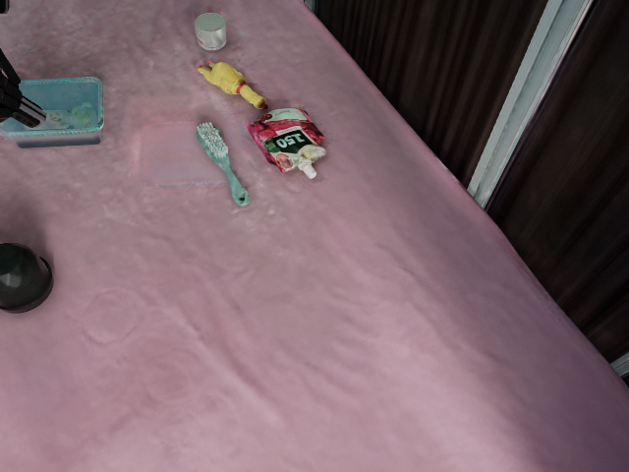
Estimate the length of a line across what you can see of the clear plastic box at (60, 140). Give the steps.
Real size ≈ 12.7 cm
Endpoints: (16, 145), (101, 136)
Size in the image = √((101 - 16)² + (145 - 136)²) = 85 px
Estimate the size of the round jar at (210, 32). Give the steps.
Real size ≈ 6.0 cm
Endpoints: (210, 13), (210, 46)
Size in the image = 46 - 13 = 33 px
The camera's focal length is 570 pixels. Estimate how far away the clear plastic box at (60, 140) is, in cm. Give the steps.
Distance = focal length · real size / size in the image = 570 · 12.7 / 85 = 85.2 cm
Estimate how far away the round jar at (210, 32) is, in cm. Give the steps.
Distance = focal length · real size / size in the image = 570 · 6.0 / 33 = 103.6 cm
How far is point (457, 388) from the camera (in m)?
0.711
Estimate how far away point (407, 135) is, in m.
0.933
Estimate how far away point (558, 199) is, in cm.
85.2
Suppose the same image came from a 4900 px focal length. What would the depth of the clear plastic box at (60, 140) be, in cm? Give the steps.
Distance = focal length · real size / size in the image = 4900 · 12.7 / 85 = 732.1 cm
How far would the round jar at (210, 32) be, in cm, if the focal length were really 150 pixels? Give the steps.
Distance = focal length · real size / size in the image = 150 · 6.0 / 33 = 27.3 cm
